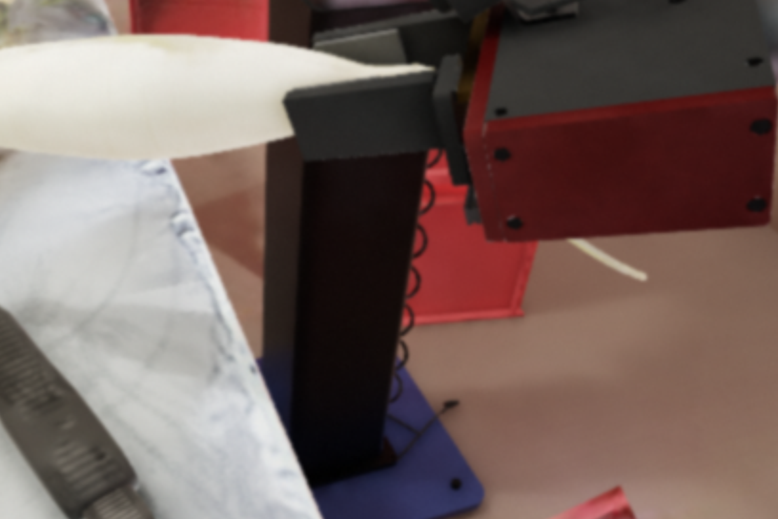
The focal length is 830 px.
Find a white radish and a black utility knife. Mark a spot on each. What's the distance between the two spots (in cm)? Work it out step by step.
White radish: at (164, 81), depth ≈ 32.2 cm
Black utility knife: at (16, 369), depth ≈ 37.0 cm
Difference in the image plane ≈ 13.9 cm
Depth difference = 37.0 - 32.2 = 4.8 cm
Total distance = sqrt(difference in the image plane^2 + depth difference^2) = sqrt(13.9^2 + 4.8^2) = 14.7 cm
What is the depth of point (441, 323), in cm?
167.4
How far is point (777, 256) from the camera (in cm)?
192.7
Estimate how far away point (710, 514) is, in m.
1.339
